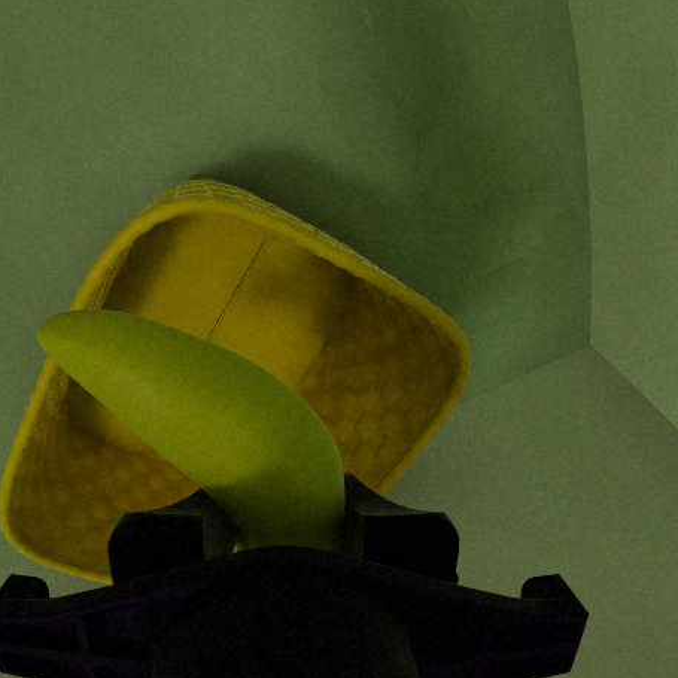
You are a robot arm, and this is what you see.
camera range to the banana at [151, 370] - 0.121 metres
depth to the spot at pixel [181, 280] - 0.308 metres
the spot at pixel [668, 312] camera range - 0.322 metres
